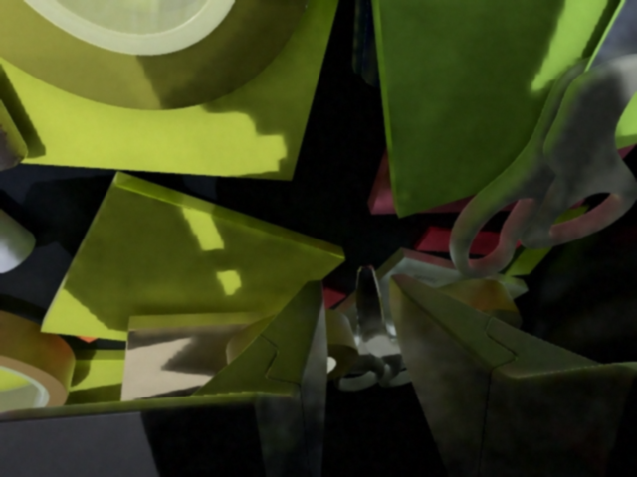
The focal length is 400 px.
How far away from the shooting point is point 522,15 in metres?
0.07

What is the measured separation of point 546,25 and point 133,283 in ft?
0.41

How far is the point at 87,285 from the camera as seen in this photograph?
0.12 metres

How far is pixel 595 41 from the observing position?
0.263 feet

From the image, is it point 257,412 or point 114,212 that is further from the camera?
point 114,212

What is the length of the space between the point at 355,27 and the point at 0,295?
5.56 inches

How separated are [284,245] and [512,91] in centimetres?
7.5

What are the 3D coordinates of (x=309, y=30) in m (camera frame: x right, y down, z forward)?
(-0.002, -0.041, 0.078)

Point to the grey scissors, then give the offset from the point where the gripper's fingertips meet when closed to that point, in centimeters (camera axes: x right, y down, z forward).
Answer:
(554, 177), offset (5.1, -3.2, -0.7)

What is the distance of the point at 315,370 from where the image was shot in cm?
7.4

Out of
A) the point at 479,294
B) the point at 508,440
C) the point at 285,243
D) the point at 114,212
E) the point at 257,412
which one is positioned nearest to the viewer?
the point at 257,412

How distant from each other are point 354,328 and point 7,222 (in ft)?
0.45

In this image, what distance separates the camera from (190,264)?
0.12 metres

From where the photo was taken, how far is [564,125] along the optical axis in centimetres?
8.8

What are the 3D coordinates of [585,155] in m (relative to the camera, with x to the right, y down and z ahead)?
(0.066, -0.021, 0.098)

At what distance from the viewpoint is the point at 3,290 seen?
0.13 m

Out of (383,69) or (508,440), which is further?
(383,69)

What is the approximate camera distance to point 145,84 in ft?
0.21
